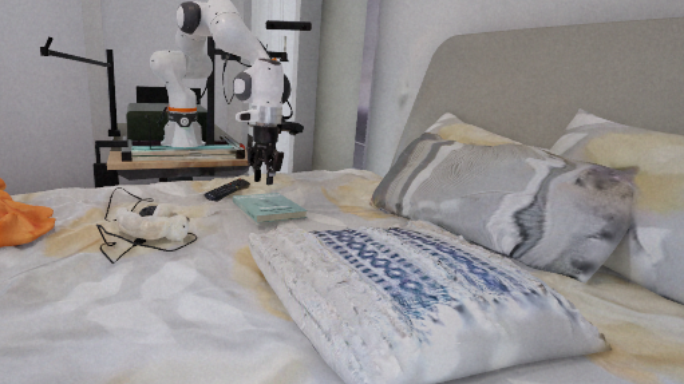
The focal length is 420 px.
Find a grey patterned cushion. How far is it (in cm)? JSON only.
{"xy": [554, 234], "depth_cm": 98.8}
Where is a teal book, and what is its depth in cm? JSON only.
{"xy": [261, 209], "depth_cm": 123.3}
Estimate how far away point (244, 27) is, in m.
1.334
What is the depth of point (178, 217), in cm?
109.6
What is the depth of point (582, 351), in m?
0.687
